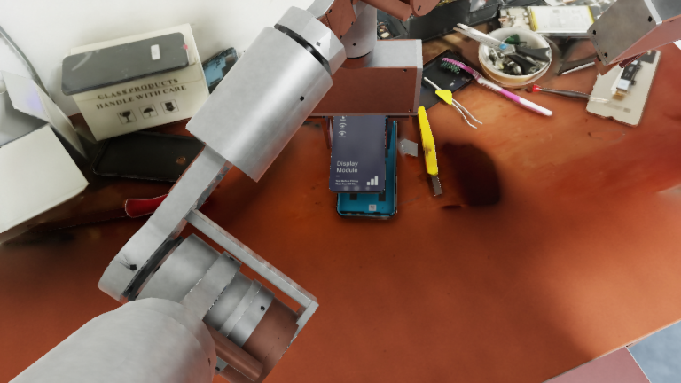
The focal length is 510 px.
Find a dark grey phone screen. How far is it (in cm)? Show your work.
Position in the image: (119, 66)
Opposite edges: (61, 77), (187, 49)
Size in the image = sqrt((187 - 61)**2 + (77 - 49)**2) = 129 px
Physical size ~ 17.4 cm
Distance from the camera = focal length * physical size / size in the image = 510 * 17.4 / 129 = 68.8 cm
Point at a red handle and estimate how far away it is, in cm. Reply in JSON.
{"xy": [130, 208], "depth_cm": 70.0}
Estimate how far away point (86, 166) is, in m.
0.766
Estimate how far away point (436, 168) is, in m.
0.709
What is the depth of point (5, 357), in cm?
62.4
